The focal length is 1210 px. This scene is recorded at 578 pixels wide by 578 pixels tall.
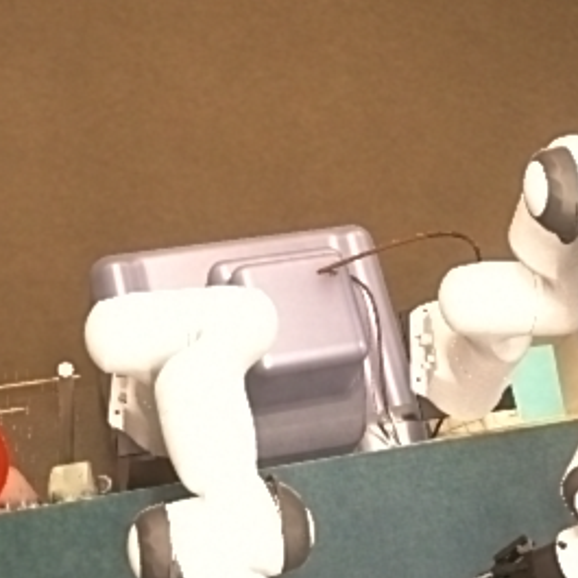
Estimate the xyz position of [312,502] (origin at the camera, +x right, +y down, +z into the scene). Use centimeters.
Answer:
(3.9, 34.3, 194.0)

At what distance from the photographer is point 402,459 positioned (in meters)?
1.995

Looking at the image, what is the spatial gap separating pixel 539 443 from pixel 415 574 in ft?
1.067

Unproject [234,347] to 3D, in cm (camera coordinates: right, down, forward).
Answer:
(-6.9, 7.7, 158.9)

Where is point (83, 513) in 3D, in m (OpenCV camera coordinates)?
(-0.309, 0.343, 1.882)

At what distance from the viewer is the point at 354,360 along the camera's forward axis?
205.1cm

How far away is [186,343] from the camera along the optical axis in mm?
1623

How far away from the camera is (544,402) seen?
2.603 meters

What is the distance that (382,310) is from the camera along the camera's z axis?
2493 millimetres

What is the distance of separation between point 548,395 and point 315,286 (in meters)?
0.783

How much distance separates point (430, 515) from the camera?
77.10 inches

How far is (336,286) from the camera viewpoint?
82.11 inches

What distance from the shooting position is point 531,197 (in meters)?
1.461

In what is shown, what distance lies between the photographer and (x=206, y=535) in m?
1.415

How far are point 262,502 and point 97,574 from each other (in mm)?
505

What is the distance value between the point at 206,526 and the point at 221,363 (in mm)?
220

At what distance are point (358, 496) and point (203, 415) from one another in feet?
1.891
